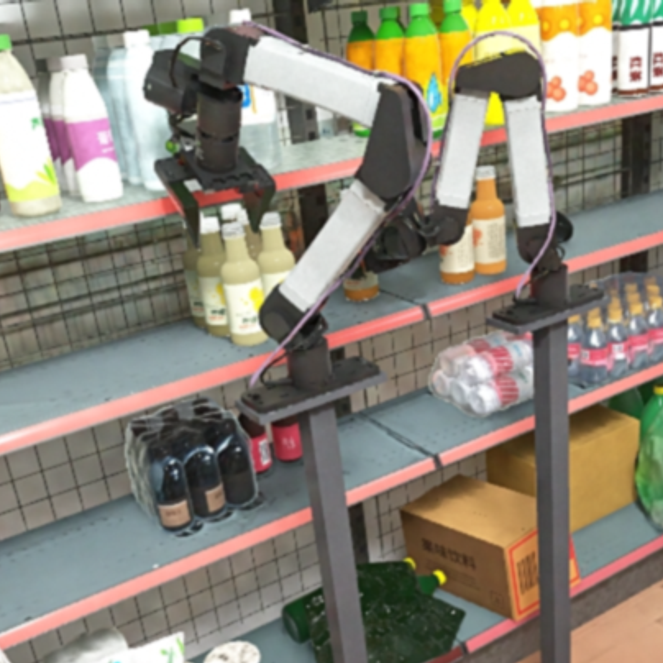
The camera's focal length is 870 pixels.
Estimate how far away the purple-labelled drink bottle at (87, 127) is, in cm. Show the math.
True size ~ 19.9 cm
Edge pixels: (71, 55), (104, 201)
Apparent size = sqrt((104 - 71)**2 + (201 - 55)**2) = 150 px
Depth = focal length * true size / apparent size = 870 * 19.9 / 150 = 115.4 cm
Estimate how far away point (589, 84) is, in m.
1.650
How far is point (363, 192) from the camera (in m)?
1.065
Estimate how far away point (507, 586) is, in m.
1.823
